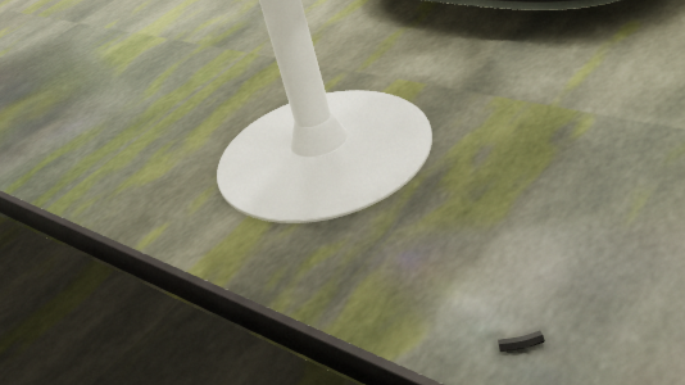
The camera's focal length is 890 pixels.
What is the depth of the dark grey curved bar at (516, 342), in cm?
85.0
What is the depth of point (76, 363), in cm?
100.1
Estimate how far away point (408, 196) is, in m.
1.09
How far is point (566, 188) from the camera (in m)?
1.03
